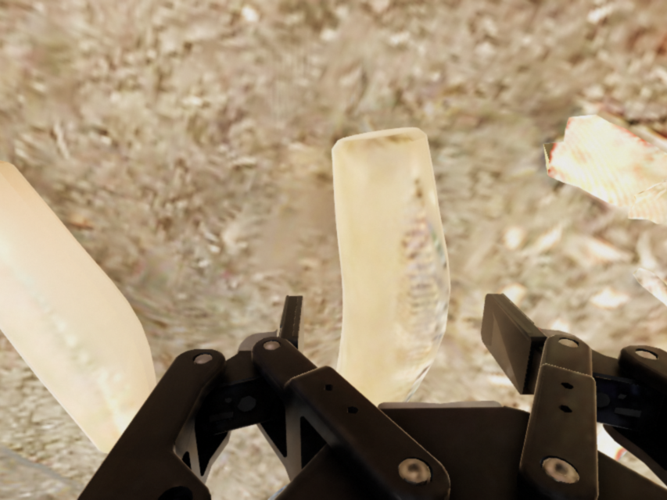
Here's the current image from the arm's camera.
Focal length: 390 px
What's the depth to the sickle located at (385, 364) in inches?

6.2 inches

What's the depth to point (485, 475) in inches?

2.9 inches

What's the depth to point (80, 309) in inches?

6.0 inches

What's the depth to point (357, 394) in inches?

3.4 inches

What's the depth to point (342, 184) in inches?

5.7 inches

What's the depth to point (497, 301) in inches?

5.9 inches

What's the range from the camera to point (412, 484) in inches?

2.6 inches

